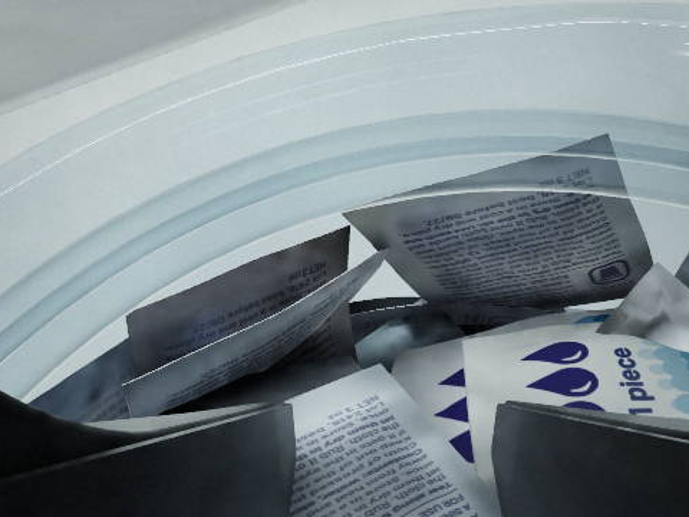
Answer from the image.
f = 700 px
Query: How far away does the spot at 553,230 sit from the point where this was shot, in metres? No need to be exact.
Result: 0.13 metres
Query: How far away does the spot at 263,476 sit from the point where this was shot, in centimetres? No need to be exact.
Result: 8 centimetres
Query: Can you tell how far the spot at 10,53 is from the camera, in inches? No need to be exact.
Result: 18 inches
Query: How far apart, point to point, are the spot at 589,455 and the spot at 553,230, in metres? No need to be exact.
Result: 0.07 metres
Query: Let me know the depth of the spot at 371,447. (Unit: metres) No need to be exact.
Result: 0.12 metres
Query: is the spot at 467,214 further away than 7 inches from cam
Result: no
